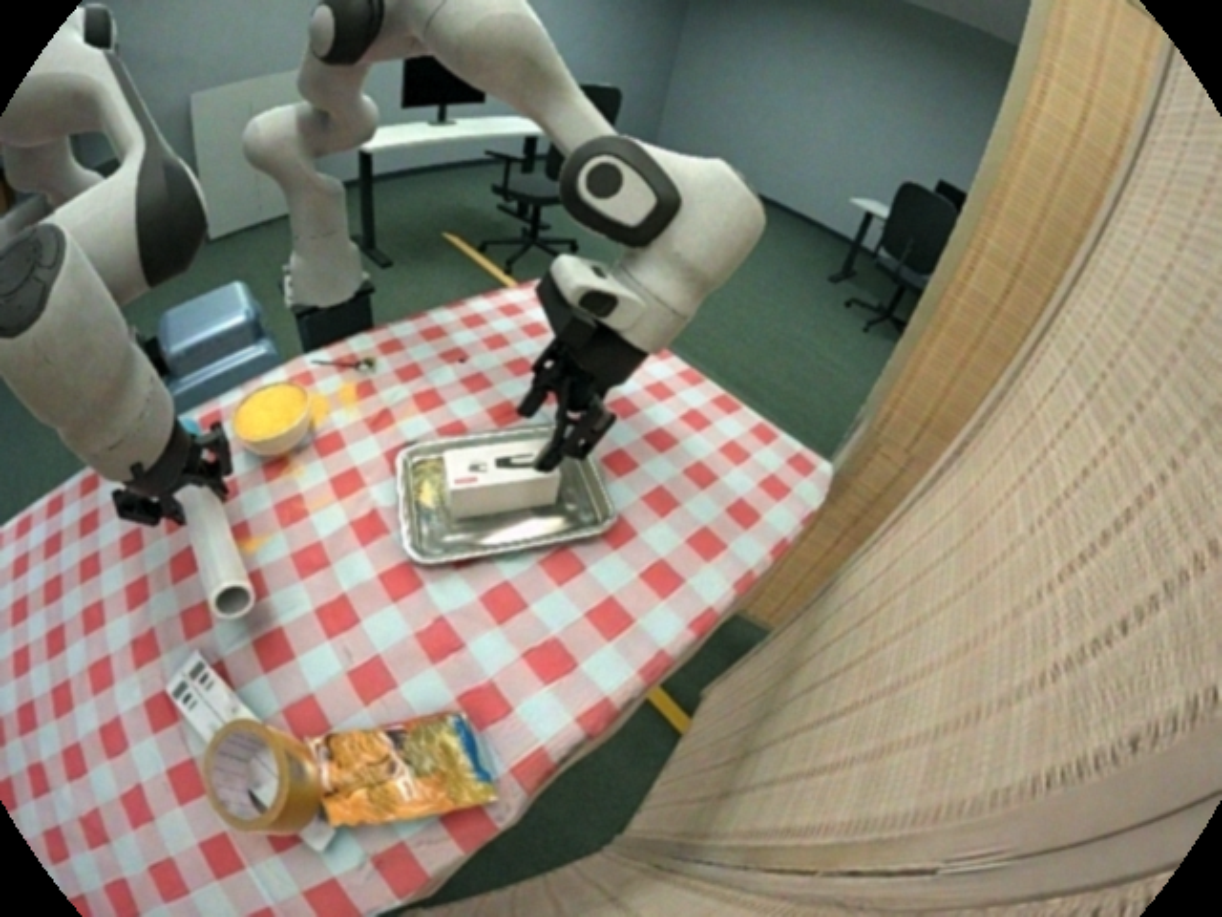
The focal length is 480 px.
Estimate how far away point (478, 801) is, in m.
0.311
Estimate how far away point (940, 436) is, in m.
0.726
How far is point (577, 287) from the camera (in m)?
0.368
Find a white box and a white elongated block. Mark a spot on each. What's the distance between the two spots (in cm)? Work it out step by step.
White box: pixel (489, 472), depth ~ 51.2 cm
White elongated block: pixel (201, 698), depth ~ 30.2 cm
Difference across the image ~ 33.6 cm
Depth difference = 51.2 - 30.2 = 21.0 cm
Straight-line distance = sqrt(difference across the image**2 + depth difference**2) = sqrt(33.6**2 + 21.0**2) = 39.6 cm
